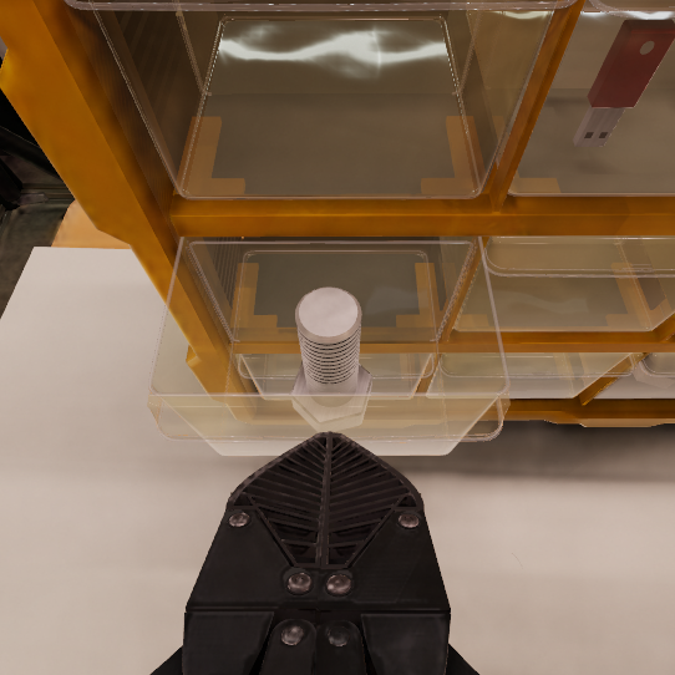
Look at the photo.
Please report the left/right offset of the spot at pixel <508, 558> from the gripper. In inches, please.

4.6 inches right.

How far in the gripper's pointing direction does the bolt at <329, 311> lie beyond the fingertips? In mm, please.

About 25 millimetres.

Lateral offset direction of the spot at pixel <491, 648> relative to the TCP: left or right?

Right.

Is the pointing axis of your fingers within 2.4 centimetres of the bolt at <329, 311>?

No.

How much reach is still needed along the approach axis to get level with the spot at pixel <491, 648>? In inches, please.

About 3.4 inches.

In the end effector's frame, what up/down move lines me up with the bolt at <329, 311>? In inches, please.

1.9 inches up.

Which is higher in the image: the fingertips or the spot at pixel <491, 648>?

The fingertips.

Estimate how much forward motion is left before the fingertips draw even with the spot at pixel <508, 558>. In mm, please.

About 122 millimetres.

